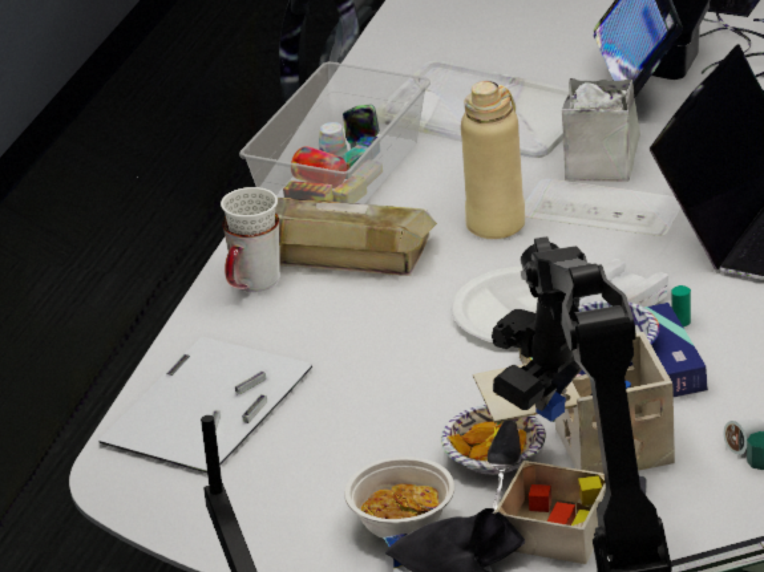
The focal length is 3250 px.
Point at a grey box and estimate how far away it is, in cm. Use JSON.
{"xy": [587, 126], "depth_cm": 524.2}
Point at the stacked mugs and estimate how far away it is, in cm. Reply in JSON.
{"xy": [245, 258], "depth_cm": 506.6}
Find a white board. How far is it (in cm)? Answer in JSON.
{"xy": [174, 441], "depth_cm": 478.1}
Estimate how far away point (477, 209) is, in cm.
515.9
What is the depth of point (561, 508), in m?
4.53
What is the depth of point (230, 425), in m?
4.80
